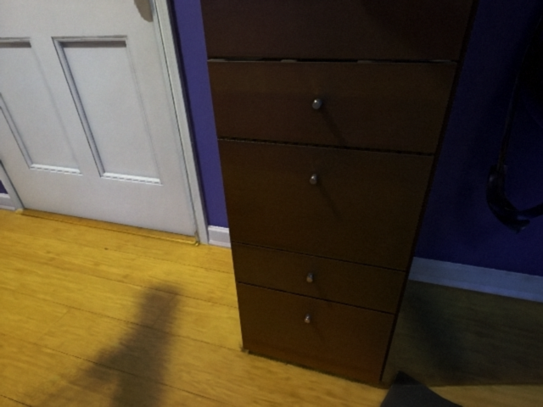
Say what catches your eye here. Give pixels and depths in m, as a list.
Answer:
- drawer [363,331]: 0.705 m

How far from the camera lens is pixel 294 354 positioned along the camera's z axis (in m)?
0.818

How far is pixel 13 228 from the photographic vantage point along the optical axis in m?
1.446

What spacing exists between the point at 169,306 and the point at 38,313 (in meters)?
0.415

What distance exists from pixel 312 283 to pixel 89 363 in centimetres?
66.7

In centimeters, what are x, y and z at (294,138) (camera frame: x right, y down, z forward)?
(3.8, -10.5, 52.5)

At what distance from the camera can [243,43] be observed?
0.473 meters

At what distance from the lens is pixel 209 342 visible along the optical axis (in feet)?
3.005

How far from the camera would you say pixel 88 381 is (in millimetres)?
835

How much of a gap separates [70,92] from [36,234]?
2.179ft

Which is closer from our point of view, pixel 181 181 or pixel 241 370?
pixel 241 370

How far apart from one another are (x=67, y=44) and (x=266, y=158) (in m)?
0.930

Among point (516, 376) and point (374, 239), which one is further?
point (516, 376)

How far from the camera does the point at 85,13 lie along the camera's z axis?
96.4cm

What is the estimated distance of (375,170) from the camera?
0.511 metres

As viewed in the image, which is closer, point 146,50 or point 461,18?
point 461,18

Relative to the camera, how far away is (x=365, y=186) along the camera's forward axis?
530 millimetres

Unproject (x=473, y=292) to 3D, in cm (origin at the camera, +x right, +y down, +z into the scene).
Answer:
(64.7, 28.4, 103.6)
